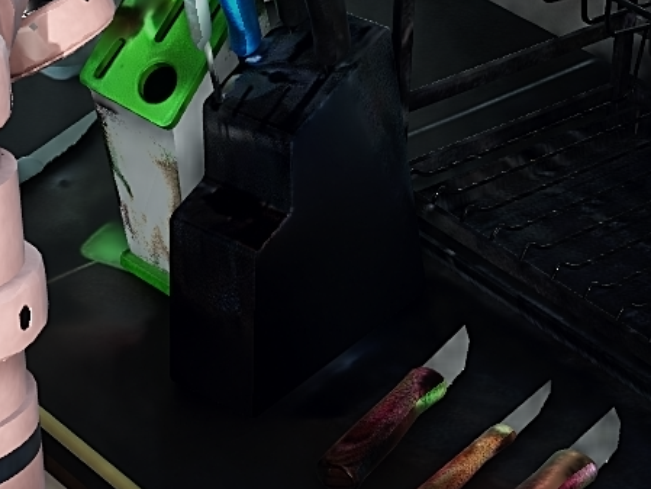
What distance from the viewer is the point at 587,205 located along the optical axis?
155.3cm

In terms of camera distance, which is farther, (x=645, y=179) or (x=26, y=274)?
(x=645, y=179)

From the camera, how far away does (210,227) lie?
1305mm

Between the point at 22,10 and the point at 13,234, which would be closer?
the point at 13,234

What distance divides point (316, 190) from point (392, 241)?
10.5 centimetres

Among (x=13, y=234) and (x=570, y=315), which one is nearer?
(x=13, y=234)

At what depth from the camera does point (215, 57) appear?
136.1cm

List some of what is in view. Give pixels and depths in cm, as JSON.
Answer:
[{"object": "black knife block", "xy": [244, 325], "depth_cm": 131.5}, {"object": "small knife", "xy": [566, 470], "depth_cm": 128.4}]

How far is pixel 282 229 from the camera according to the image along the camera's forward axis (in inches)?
51.16

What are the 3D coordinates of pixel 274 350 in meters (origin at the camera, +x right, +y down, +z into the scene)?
(-0.028, 0.059, 1.337)

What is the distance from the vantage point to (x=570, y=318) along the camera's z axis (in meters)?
1.440

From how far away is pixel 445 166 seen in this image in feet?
5.086

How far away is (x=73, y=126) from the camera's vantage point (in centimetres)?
161.4

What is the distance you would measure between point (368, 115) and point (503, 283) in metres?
0.187

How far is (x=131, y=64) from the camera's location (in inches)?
54.20

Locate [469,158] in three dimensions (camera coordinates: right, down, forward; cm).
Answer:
(9.2, -5.5, 153.4)

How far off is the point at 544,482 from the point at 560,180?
0.296 metres

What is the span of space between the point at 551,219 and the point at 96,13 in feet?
2.255
